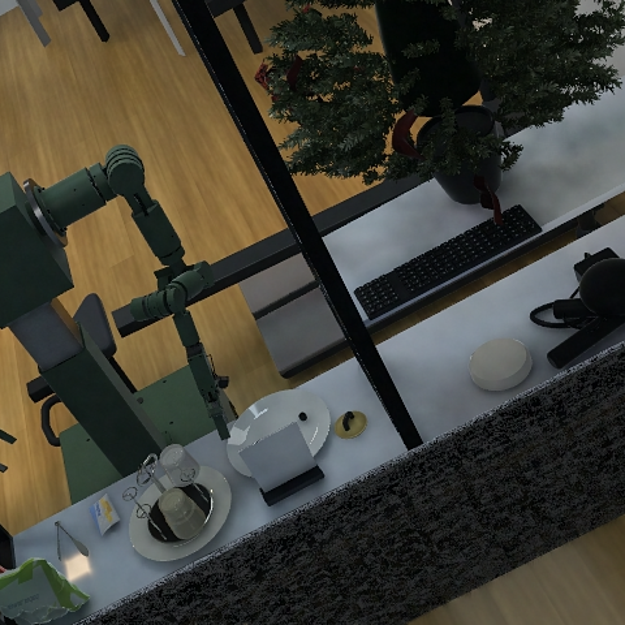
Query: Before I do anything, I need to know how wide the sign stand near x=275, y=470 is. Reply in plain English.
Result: I'd estimate 0.14 m.
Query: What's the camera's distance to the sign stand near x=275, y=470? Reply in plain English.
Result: The depth is 2.55 m.
